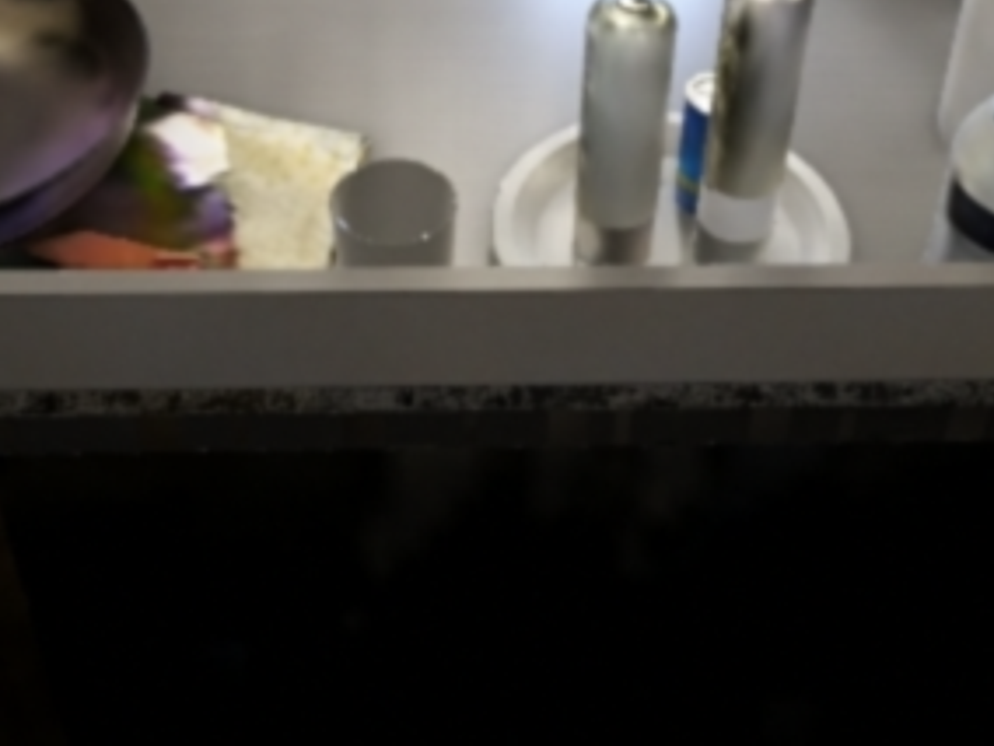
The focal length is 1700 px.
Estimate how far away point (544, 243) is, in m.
1.094
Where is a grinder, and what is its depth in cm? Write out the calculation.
Position in the image: (743, 222)
Opposite edges: (697, 220), (772, 229)
Apparent size = sqrt((772 - 697)**2 + (229 - 220)**2) = 76 px
Real size ~ 4.7 cm
Depth = focal length * real size / apparent size = 1700 * 4.7 / 76 = 105.1 cm
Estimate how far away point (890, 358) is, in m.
1.007
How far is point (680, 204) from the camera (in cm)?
111.9
